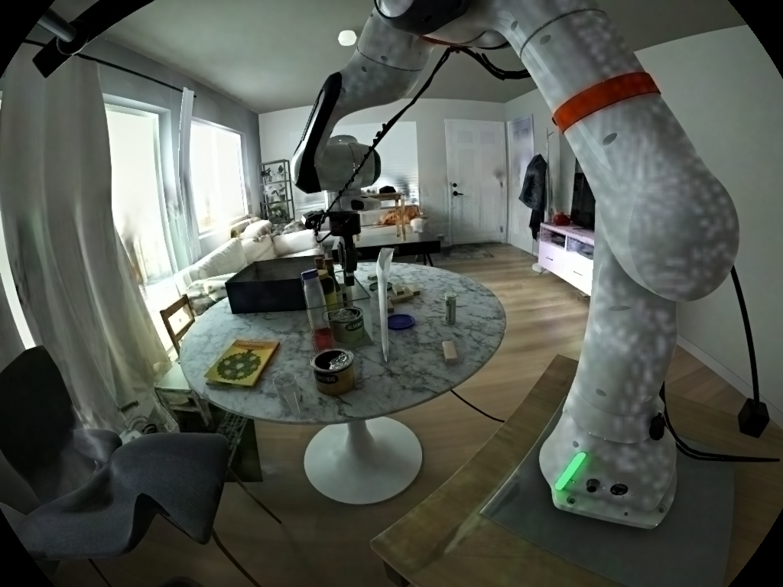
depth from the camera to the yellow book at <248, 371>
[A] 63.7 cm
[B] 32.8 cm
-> [A]
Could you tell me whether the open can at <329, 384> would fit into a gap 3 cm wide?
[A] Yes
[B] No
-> [B]
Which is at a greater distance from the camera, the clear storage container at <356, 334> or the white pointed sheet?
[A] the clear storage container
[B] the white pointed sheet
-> [A]
